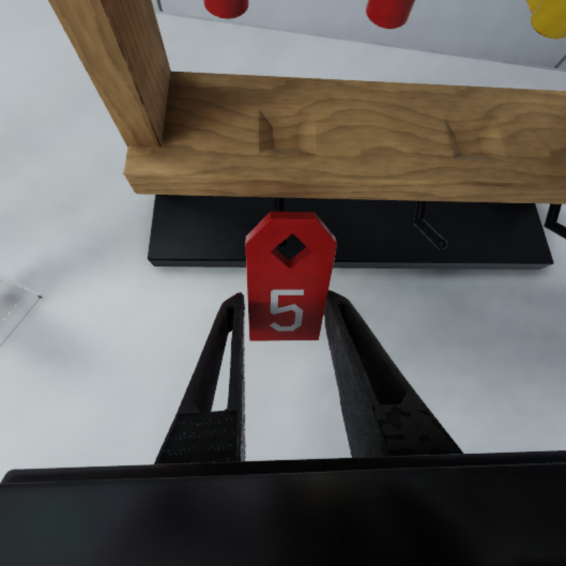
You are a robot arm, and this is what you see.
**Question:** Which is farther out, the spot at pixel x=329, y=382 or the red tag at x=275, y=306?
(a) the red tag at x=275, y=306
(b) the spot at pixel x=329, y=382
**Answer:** (b)

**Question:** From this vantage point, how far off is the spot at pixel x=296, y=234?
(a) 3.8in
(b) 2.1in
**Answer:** (a)

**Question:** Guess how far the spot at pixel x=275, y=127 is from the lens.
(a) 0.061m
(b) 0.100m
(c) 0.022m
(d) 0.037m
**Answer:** (b)

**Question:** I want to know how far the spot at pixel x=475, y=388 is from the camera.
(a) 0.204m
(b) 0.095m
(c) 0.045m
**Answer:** (a)

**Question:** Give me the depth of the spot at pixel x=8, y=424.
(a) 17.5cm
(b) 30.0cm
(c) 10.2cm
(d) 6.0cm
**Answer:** (a)

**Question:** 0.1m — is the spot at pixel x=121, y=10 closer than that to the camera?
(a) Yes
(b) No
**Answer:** (a)

